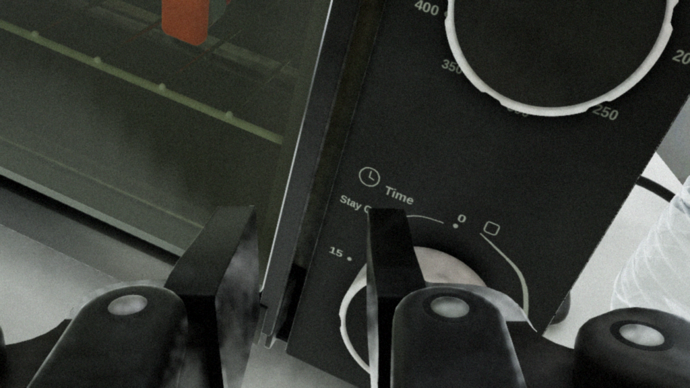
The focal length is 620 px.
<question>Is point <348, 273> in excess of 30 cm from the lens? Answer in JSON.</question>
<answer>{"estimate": false}</answer>
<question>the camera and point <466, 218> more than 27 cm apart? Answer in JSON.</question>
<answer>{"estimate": false}</answer>
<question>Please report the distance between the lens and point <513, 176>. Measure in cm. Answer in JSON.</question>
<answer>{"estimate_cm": 15.1}</answer>
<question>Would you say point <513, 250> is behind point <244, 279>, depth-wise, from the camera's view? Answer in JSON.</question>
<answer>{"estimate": true}</answer>
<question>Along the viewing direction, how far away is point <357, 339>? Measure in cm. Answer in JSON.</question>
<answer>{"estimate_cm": 16.9}</answer>
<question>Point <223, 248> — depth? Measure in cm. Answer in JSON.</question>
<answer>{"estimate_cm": 8.9}</answer>
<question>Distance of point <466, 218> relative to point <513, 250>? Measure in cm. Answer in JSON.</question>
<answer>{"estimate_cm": 1.4}</answer>
